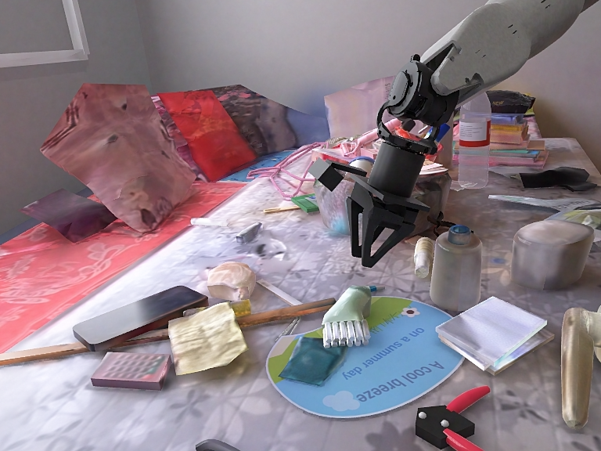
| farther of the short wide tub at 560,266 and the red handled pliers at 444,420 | The short wide tub |
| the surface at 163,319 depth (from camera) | 62.5 cm |
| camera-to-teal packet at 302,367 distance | 52.2 cm |
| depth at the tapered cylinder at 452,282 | 58.2 cm |
